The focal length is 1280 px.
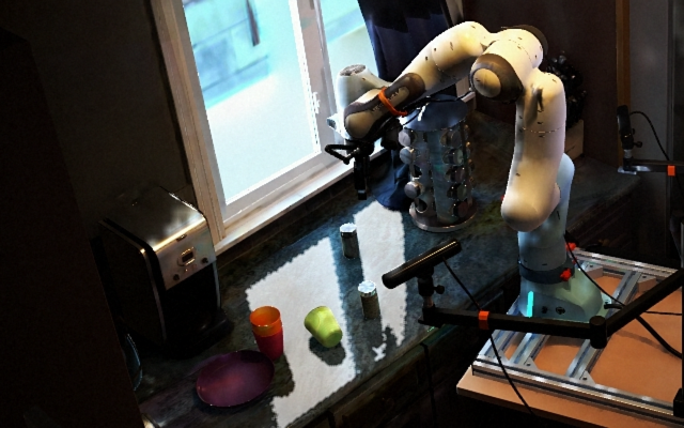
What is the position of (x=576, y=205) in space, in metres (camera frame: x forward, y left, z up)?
(3.537, -0.646, 0.022)

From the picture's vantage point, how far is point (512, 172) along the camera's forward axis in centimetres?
289.9

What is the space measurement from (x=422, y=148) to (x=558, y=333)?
104.3 cm

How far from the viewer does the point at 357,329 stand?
3233mm

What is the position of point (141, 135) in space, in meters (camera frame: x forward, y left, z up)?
(3.198, 0.499, 0.196)

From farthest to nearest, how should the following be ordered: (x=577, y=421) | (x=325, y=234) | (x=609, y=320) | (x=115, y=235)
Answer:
(x=325, y=234), (x=115, y=235), (x=577, y=421), (x=609, y=320)

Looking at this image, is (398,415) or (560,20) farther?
(560,20)

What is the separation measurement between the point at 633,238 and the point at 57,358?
2.197 metres

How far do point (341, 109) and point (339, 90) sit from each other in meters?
0.055

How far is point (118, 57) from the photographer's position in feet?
10.068

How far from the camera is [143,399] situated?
122.99 inches

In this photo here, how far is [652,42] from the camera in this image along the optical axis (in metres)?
3.383

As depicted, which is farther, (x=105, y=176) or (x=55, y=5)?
(x=105, y=176)

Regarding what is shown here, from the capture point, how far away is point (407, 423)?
10.911ft

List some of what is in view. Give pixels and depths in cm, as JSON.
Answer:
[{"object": "steel seasoning rack", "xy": [432, 223], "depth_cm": 352.0}, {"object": "purple plate", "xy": [229, 379], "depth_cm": 313.8}, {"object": "orange plastic cup", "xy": [266, 315], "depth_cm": 317.8}, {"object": "countertop appliance", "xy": [161, 266], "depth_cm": 306.3}, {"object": "green plastic cup", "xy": [330, 333], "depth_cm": 315.0}]

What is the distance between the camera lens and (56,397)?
208.5 centimetres

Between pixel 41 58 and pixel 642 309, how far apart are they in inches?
56.95

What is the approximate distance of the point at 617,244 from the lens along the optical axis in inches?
145.04
